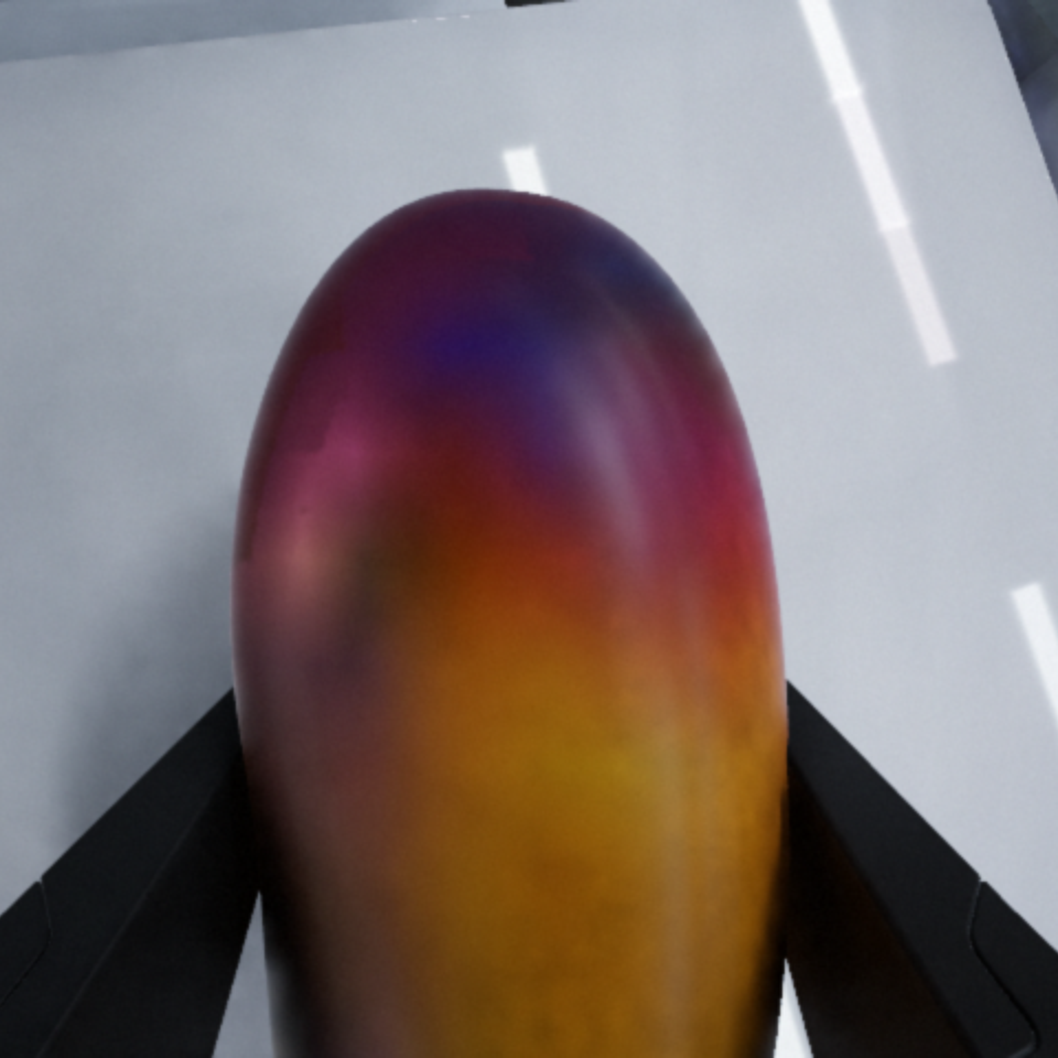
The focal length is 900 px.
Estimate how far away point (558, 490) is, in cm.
8.5
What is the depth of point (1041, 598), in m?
0.220
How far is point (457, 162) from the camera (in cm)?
19.8
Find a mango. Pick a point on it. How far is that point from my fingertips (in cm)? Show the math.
Where the fingertips would meet: at (499, 704), depth ≈ 11.4 cm
Mango: at (591, 488), depth ≈ 8.5 cm
Ahead = object depth - fingertip depth = 8.5 - 11.4 = -2.9 cm
Right of the fingertips ≈ 0.9 cm
Down from the fingertips ≈ -2.6 cm
Distance = √(ahead² + right² + down²) = √((-2.9)² + 0.9² + (-2.6)²) = 4.0 cm
